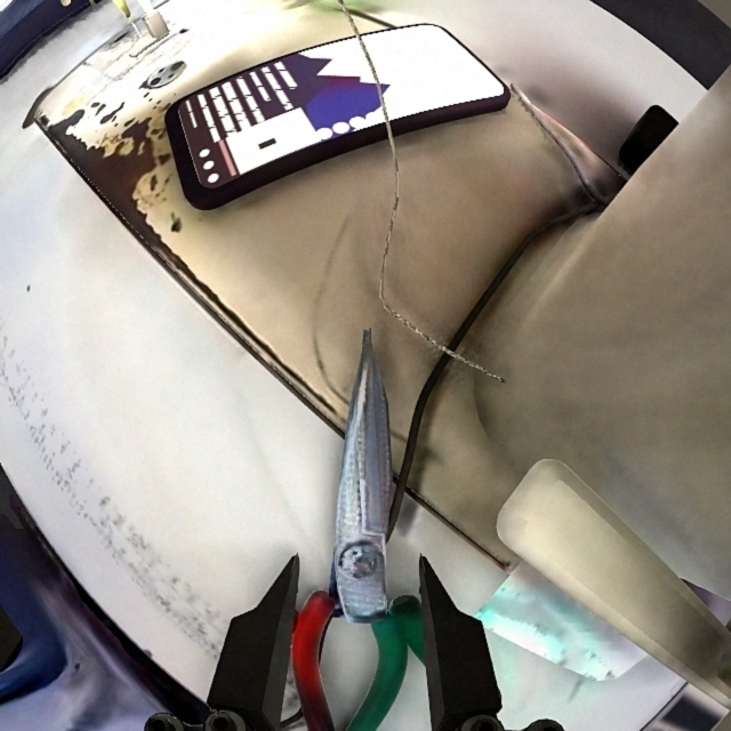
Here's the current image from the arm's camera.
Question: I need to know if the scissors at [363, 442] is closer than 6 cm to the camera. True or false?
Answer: False

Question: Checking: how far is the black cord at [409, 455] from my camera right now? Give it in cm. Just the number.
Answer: 12.1

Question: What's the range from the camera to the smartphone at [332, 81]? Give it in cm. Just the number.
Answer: 13.9

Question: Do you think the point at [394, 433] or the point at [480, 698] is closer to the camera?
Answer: point at [480, 698]

